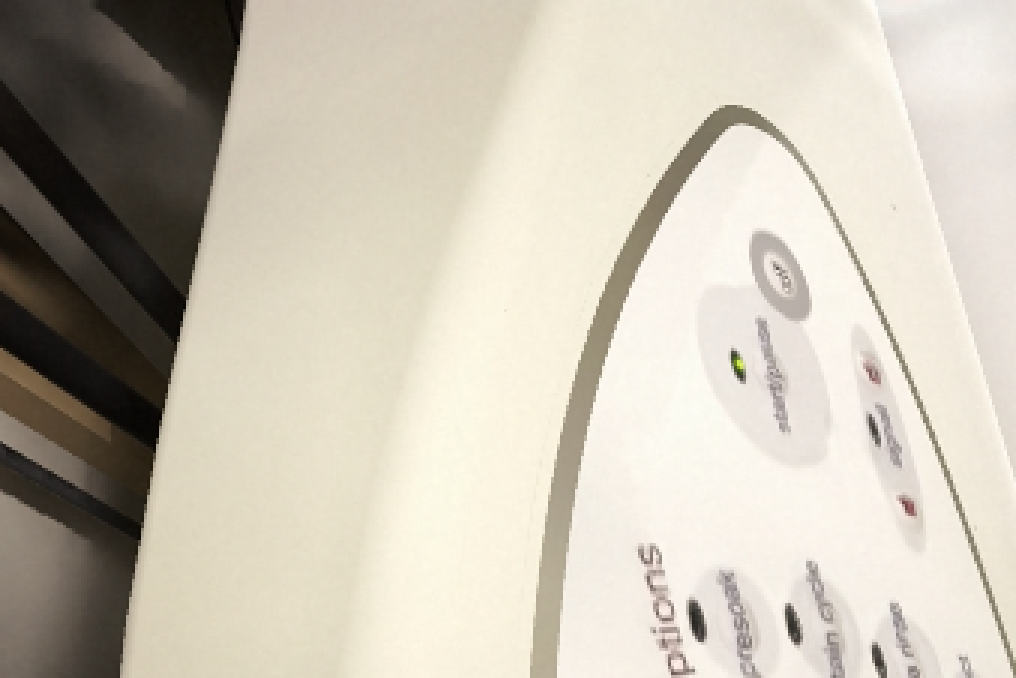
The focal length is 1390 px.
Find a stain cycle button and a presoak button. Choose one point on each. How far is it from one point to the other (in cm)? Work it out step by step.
Stain cycle button: pixel (834, 628), depth ≈ 22.9 cm
Presoak button: pixel (741, 628), depth ≈ 21.2 cm
Gap across the image ≈ 1.7 cm
Depth gap = 22.9 - 21.2 = 1.7 cm
Straight-line distance = sqrt(gap across the image^2 + depth gap^2) = sqrt(1.7^2 + 1.7^2) = 2.4 cm
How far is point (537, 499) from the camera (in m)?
0.195
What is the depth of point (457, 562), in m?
0.182
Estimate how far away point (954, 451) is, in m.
0.286
